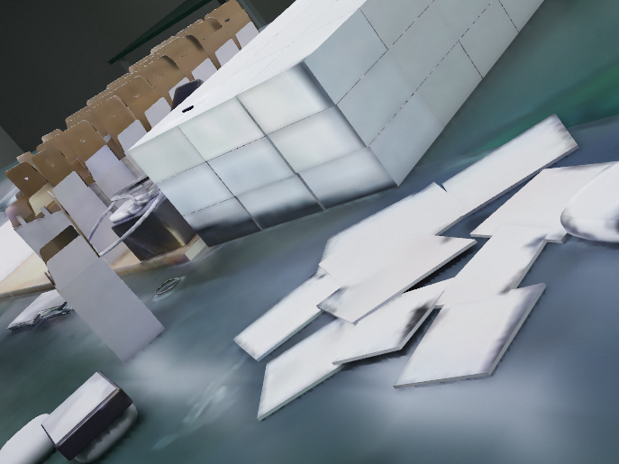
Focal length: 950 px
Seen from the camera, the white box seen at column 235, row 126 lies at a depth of 98.7 centimetres.
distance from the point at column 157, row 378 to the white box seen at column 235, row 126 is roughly 26.8 centimetres
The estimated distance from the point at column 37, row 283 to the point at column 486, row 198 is 107.0 centimetres.
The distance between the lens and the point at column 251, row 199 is 105.9 centimetres.
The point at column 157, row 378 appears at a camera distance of 90.9 centimetres.
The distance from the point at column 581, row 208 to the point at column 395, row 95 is 37.3 centimetres.
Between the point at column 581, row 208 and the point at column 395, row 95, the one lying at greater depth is the point at column 395, row 95.
